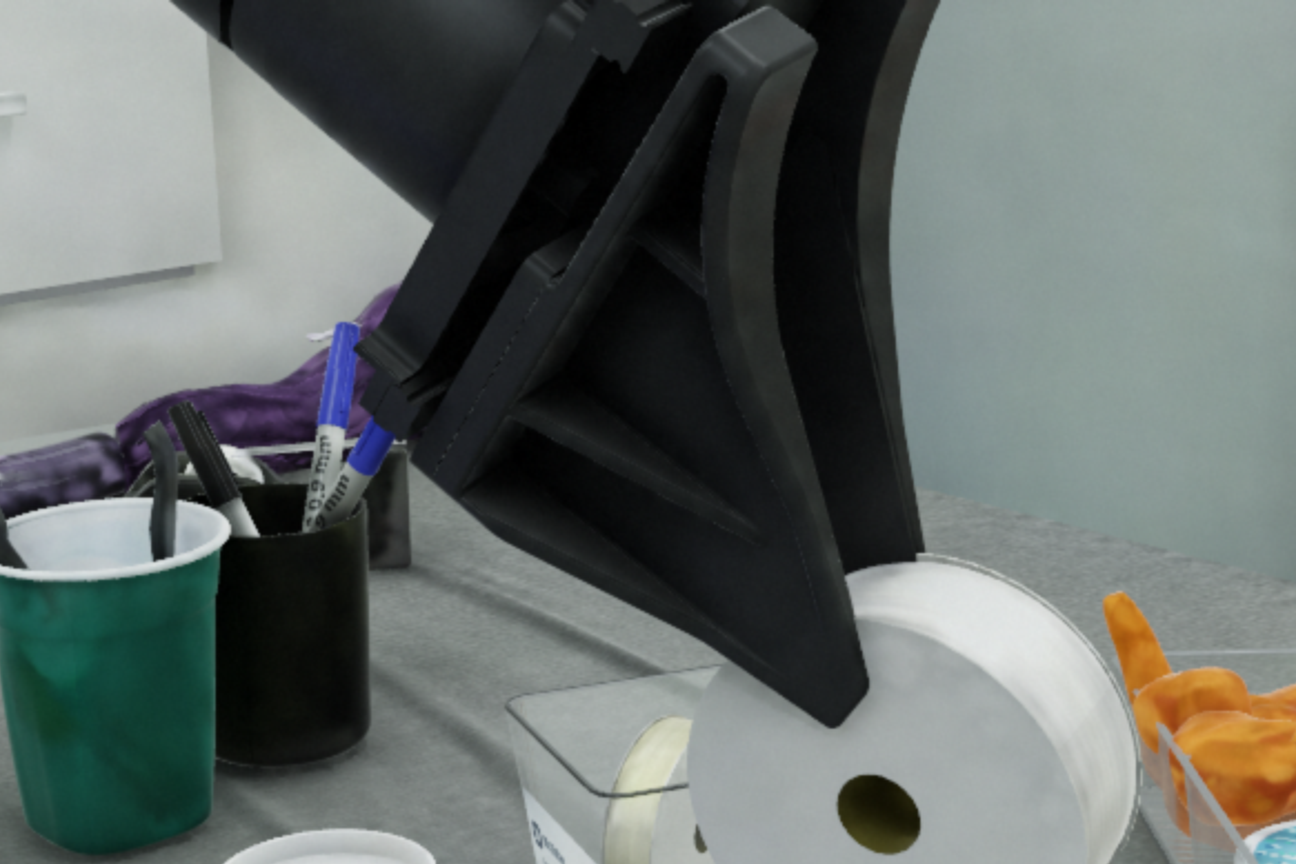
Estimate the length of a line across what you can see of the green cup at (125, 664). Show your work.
Actual span ≈ 14.3 cm
Opposite edges: (91, 499), (162, 841)
Span in pixels = √((162 - 91)² + (841 - 499)²) = 349 px
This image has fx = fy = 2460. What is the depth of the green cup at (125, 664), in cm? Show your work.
Distance = focal length × actual span / span in pixels = 2460 × 14.3 / 349 = 100.8 cm
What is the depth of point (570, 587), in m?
1.262
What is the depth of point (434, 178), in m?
0.408
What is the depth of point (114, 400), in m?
1.537
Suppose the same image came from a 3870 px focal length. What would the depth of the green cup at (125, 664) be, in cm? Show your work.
Distance = focal length × actual span / span in pixels = 3870 × 14.3 / 349 = 158.6 cm
